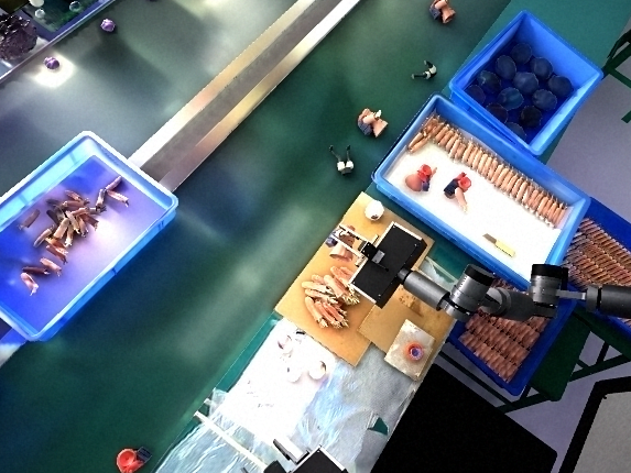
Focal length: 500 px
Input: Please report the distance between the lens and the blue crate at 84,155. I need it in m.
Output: 1.24
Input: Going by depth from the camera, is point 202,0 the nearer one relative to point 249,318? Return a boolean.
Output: False
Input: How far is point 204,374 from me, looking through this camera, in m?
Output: 1.12
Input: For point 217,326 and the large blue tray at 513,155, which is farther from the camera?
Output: large blue tray at 513,155
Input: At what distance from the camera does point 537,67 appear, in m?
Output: 1.60
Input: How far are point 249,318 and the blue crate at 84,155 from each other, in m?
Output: 0.57
